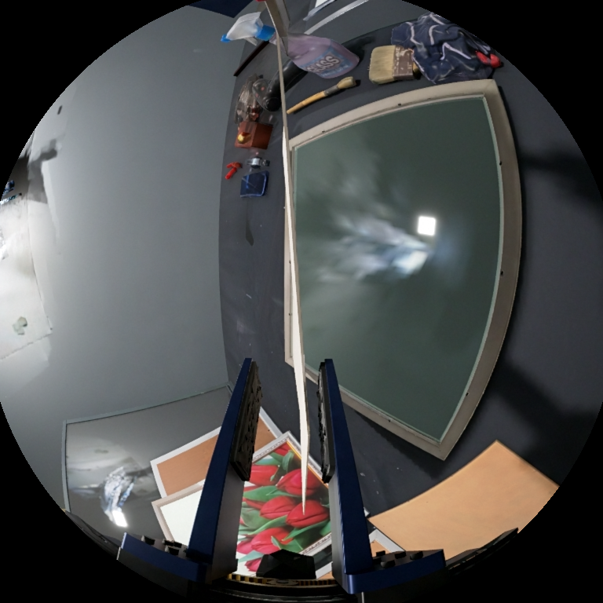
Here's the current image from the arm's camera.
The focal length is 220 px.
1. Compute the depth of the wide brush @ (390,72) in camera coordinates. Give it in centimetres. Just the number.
16.3
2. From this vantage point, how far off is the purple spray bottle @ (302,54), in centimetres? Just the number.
19.3
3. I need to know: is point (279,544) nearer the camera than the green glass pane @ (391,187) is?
No
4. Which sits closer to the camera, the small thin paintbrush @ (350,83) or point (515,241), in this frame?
point (515,241)
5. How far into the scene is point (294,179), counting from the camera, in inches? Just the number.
14.8
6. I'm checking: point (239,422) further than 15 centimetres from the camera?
No
